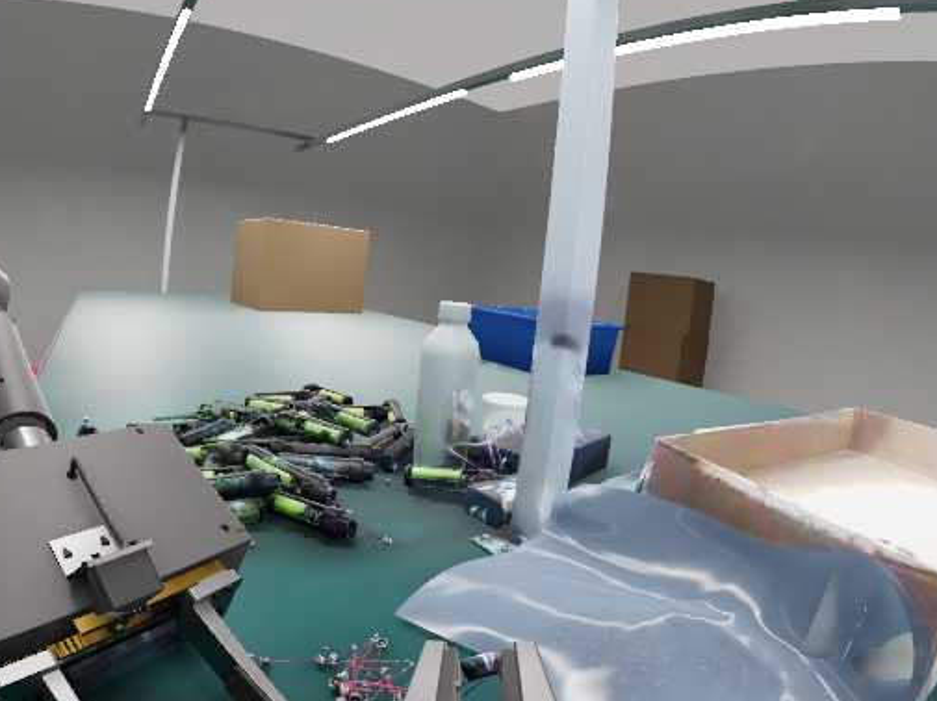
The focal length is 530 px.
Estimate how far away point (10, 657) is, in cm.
10.5
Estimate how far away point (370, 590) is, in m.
0.338
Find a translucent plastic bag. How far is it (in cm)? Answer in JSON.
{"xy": [657, 644], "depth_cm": 25.8}
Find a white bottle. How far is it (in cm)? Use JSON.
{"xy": [455, 362], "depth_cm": 55.1}
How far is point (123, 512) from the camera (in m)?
0.179
